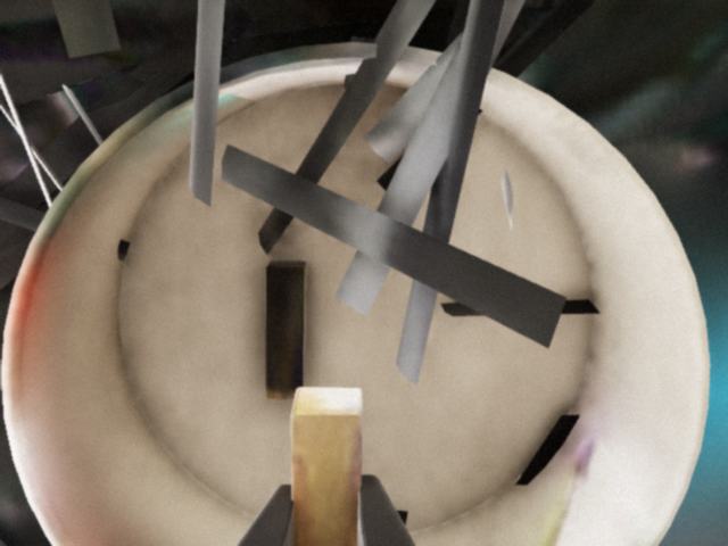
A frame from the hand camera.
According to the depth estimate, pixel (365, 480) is 104 millimetres from the camera.
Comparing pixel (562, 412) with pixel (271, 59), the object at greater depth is pixel (562, 412).
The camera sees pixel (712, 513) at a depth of 218 millimetres.
